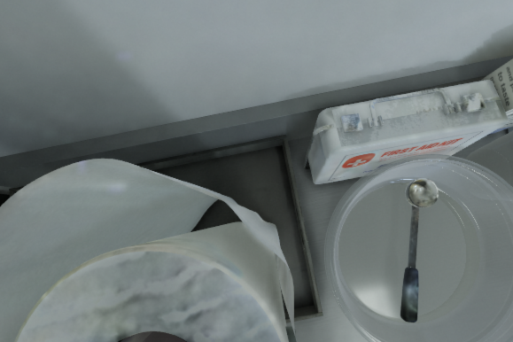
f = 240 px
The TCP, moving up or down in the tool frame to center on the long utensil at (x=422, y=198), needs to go 2.8 centimeters down.
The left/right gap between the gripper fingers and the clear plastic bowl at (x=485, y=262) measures 32.3 centimeters right.
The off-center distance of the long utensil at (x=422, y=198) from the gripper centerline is 23.4 centimeters right.
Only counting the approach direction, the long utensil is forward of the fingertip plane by 25.4 centimeters.
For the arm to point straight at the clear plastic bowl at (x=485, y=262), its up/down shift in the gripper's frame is 11.2 centimeters down.
